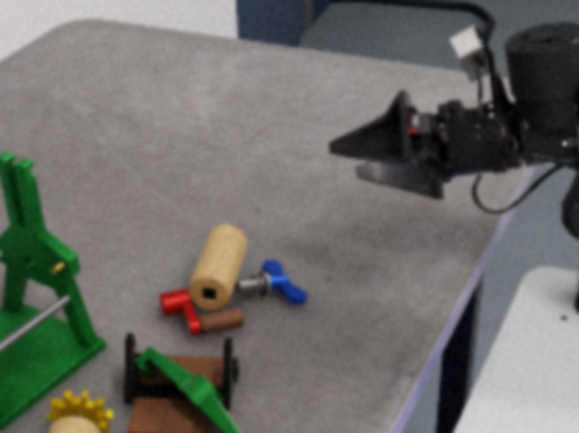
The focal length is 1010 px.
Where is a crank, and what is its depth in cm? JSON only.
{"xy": [173, 306], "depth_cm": 92.2}
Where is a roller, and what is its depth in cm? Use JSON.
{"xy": [226, 243], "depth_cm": 96.0}
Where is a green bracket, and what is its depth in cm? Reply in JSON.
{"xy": [181, 378], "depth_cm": 80.8}
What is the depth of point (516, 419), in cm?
79.6
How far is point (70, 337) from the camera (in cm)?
90.0
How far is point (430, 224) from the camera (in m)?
1.04
